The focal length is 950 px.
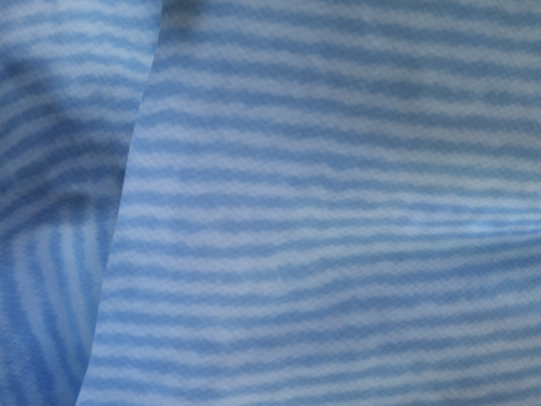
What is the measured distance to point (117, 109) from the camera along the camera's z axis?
0.845 ft

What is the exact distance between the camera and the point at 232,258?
227 mm

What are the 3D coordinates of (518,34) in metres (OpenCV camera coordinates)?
(0.057, -0.039, 0.218)

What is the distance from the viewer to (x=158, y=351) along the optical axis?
0.767ft

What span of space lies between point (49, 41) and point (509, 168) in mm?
129

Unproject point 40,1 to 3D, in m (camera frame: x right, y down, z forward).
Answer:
(-0.062, -0.054, 0.256)

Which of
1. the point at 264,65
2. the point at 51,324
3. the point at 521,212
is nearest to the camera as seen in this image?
the point at 264,65

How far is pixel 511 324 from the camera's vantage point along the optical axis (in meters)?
0.257

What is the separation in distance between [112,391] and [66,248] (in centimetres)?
4.1

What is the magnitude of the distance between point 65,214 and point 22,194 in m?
0.013

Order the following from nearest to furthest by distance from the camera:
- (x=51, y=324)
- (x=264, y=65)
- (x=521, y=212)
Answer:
(x=264, y=65) < (x=521, y=212) < (x=51, y=324)

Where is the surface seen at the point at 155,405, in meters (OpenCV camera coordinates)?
(-0.029, 0.051, 0.239)

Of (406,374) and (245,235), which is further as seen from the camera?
(406,374)

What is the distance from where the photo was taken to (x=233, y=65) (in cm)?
21.0

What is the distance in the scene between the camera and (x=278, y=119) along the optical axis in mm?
214

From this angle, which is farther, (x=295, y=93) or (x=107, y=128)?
(x=107, y=128)

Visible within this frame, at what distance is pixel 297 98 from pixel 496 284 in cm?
8.4

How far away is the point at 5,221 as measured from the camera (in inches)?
9.76

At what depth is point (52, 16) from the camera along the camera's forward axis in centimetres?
25.7

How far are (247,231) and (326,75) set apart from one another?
4.2 centimetres

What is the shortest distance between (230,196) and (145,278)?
29mm

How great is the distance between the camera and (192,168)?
21.8 cm
